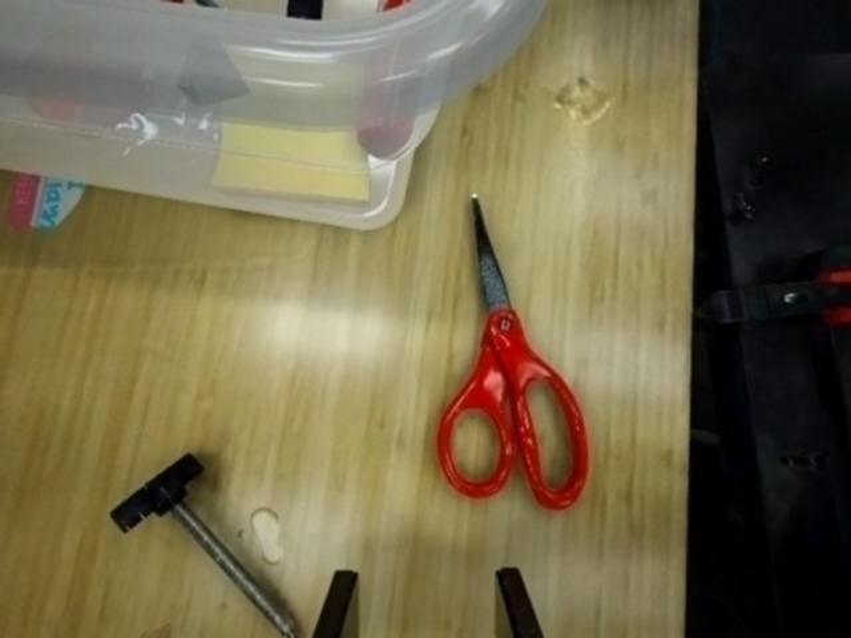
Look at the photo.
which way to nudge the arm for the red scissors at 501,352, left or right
Right
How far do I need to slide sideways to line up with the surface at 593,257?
Right 92 millimetres
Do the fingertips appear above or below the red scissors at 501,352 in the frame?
Below
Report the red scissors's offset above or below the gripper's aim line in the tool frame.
Up 72 millimetres
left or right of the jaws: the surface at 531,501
Right
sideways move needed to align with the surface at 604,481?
Right 90 millimetres
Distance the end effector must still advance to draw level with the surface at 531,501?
68 millimetres
